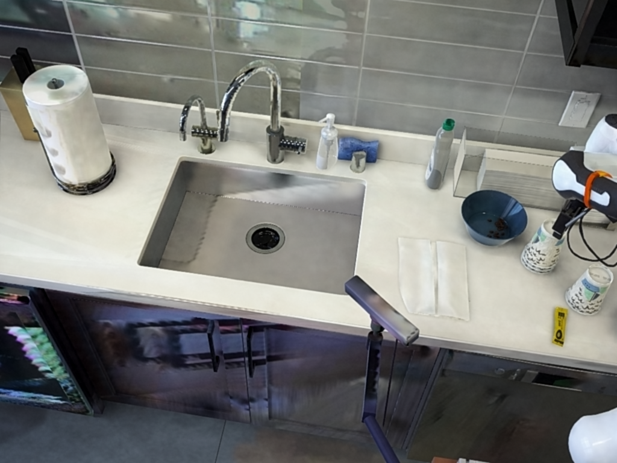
Depth reading at the white cloth @ column 440, row 292?
1.61 m
Say how far the coffee cup @ column 590, row 281 is from the blue bowl @ column 477, row 212.
0.37 m
What distance separates the coffee cup @ column 590, row 281 from the camera?
1.53 m
Give me the direct distance from the surface at column 263, row 432 to the large chrome faucet @ column 226, row 99.
1.25 m
How far from the camera would you say the large chrome faucet @ column 226, row 99 is?
1.56 m
